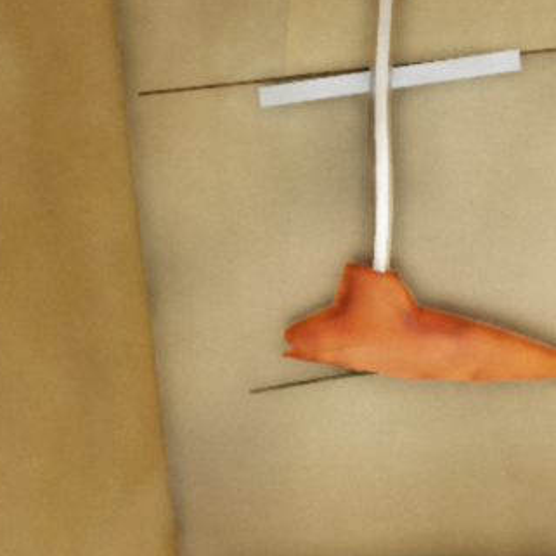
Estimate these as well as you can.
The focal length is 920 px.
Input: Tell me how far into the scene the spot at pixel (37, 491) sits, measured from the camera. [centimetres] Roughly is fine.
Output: about 24 centimetres
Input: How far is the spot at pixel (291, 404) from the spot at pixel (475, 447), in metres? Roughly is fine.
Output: about 0.08 metres
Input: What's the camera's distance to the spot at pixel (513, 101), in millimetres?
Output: about 372 millimetres
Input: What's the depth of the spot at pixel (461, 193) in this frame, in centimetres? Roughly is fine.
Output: about 38 centimetres
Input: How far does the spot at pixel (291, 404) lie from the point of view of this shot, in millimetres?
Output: about 406 millimetres
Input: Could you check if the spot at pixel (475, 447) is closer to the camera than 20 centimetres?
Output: nope
